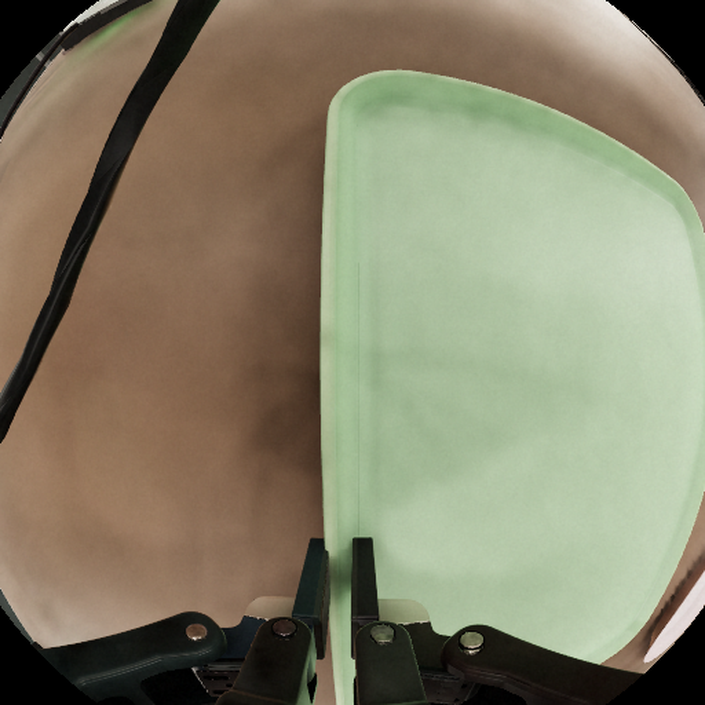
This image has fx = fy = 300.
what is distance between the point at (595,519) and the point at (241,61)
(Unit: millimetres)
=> roughly 316 millimetres
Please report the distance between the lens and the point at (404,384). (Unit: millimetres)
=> roughly 93 millimetres
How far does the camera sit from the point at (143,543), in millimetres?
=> roughly 102 millimetres
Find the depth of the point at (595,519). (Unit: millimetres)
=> roughly 95 millimetres
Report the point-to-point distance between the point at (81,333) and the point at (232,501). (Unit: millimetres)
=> roughly 110 millimetres
